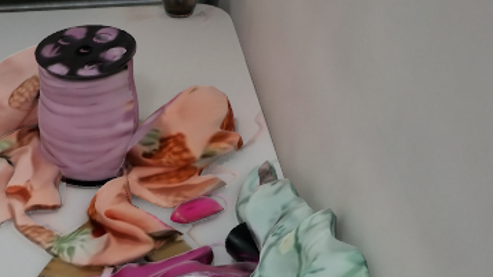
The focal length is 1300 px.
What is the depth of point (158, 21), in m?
1.81
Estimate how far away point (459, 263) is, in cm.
96.3
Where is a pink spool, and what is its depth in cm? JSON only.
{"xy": [91, 106], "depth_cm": 145.2}
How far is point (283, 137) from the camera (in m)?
1.54
